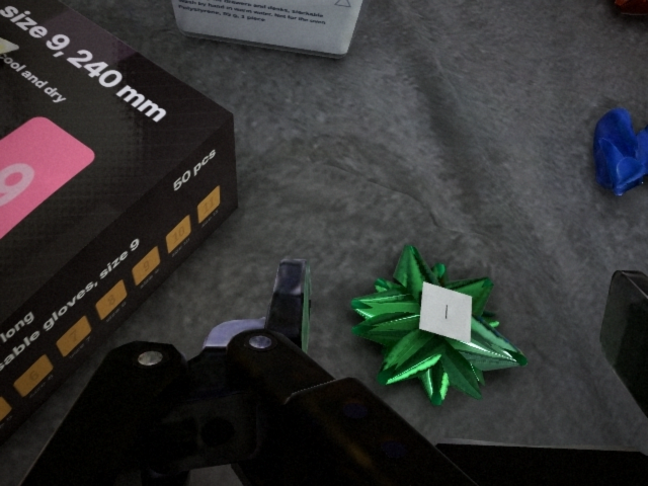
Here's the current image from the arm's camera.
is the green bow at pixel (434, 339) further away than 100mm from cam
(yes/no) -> yes
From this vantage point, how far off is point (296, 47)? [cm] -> approximately 31.5cm
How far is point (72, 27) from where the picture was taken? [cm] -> approximately 23.4cm
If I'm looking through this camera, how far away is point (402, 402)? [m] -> approximately 0.242m
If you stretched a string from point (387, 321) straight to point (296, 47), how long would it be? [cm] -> approximately 14.5cm
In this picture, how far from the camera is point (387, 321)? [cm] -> approximately 24.5cm
